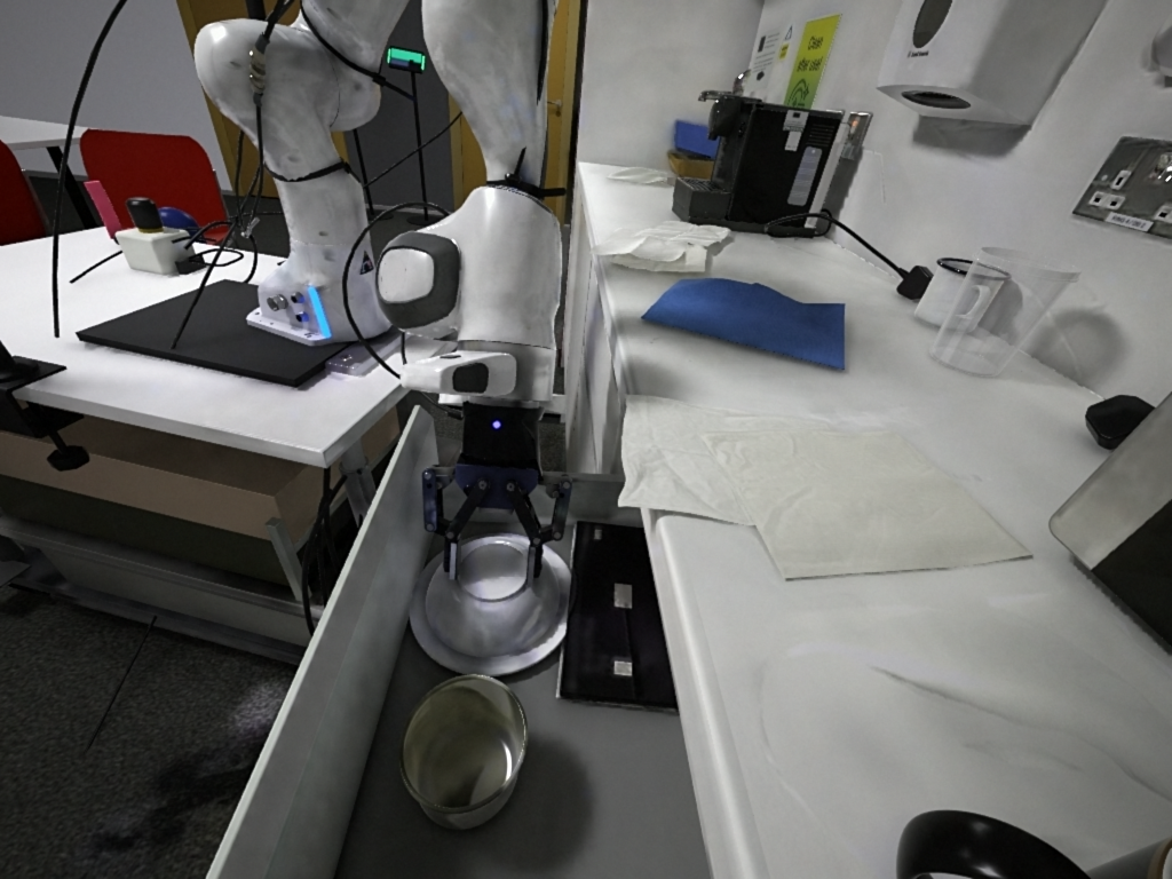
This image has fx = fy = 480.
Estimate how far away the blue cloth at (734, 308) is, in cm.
63.0
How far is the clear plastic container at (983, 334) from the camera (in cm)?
55.1
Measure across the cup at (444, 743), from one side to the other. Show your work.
Physical size ≈ 8.5 cm
Edges: (403, 730), (519, 769)
Size in the image = √((519 - 403)² + (769 - 730)²) = 122 px
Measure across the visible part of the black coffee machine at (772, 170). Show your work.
Physical size ≈ 25.2 cm
Edges: (716, 151), (818, 187)
Size in the image = √((818 - 716)² + (187 - 151)²) = 108 px
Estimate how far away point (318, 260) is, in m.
0.700
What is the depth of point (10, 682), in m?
1.007
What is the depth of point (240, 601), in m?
0.969
